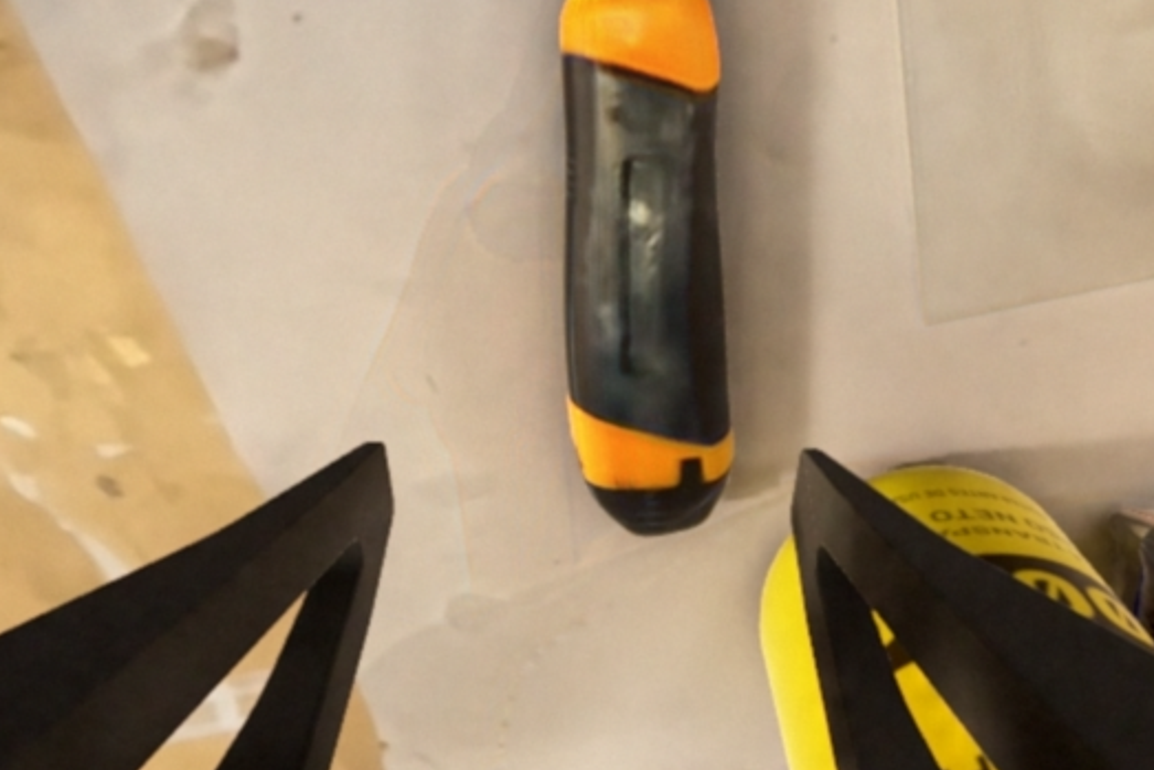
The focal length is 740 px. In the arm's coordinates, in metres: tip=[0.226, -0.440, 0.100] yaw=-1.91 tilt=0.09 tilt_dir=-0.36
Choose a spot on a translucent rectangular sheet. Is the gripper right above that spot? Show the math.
Translucent rectangular sheet: pixel (1102, 60)
Going straight down, the gripper lands at: (601, 310)
Offset right in the image ≈ 0.117 m
Offset up in the image ≈ 0.059 m
Image right, in the arm's axes = (cos(yaw), sin(yaw)) = (cos(-1.91), sin(-1.91)) = (-0.333, -0.943)
Image up, in the arm's axes = (-sin(yaw), cos(yaw)) = (0.943, -0.333)
Move = offset right × image right + offset up × image up = 0.117 × (-0.333, -0.943) + 0.059 × (0.943, -0.333) = (0.017, -0.130) m
Goal = tip + move = (0.226, -0.440) + (0.017, -0.130) = (0.243, -0.570) m
Distance to move = √(0.017² + (-0.130)²) = 0.131 m
Lined up (within 0.02 m)? 0.131 ≥ 0.02, so no
